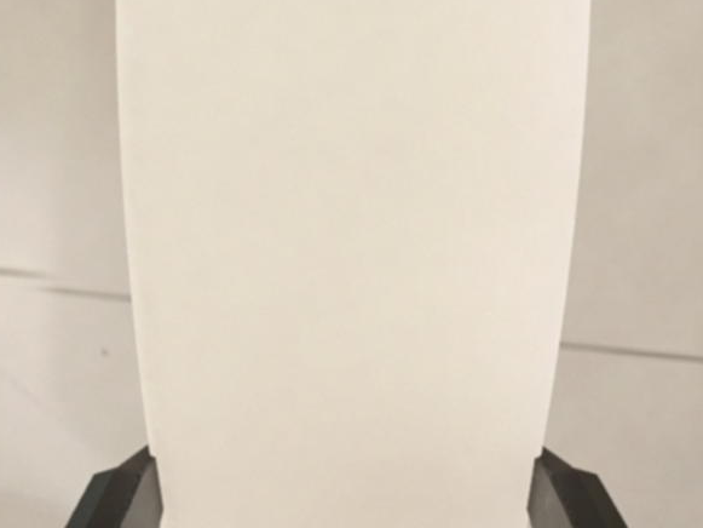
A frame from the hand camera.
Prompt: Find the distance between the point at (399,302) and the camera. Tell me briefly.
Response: 14.8 cm, roughly.

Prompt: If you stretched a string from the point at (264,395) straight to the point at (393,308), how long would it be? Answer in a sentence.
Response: I'd say 3.6 cm.

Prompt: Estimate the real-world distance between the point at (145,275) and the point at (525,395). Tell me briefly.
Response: approx 9.1 cm

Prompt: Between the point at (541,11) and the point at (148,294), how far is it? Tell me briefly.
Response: Close to 10.4 cm.

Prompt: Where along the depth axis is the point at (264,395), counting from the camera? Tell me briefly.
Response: 15.4 cm from the camera.

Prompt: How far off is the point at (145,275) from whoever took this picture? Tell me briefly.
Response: Maybe 14.6 cm.

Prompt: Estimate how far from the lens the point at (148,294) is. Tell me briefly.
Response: 14.7 cm or so.

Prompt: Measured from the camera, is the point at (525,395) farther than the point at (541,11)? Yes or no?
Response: Yes.

